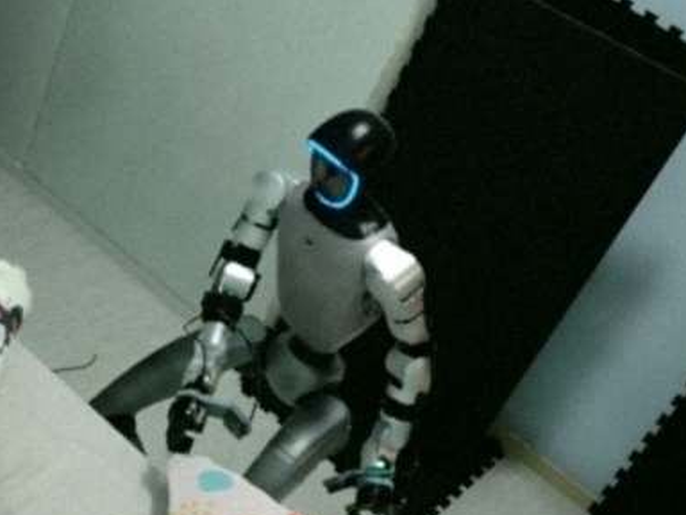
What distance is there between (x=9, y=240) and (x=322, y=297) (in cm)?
140.2

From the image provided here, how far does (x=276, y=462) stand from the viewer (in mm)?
2033

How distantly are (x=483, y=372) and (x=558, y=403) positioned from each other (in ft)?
1.296

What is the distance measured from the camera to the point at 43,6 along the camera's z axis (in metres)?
3.127

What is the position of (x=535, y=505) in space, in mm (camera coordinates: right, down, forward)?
(515, 667, 3106)

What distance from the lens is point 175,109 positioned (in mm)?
2970

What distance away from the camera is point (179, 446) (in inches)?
75.88

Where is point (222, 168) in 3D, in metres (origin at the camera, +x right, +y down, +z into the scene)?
(-0.310, -0.227, 2.936)

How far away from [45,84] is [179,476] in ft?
5.663

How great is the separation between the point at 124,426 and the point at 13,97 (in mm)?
1455

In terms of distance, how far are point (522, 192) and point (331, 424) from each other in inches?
33.28

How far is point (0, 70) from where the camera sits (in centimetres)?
327.2

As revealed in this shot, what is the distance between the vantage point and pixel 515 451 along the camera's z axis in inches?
127.89

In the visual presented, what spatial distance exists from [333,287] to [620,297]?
4.182 feet

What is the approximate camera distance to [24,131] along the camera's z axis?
10.763ft

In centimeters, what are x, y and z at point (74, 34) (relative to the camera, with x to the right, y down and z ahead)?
(-73.1, -60.4, 309.3)

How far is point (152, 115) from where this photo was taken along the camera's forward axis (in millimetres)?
3015

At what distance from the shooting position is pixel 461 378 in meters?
2.887
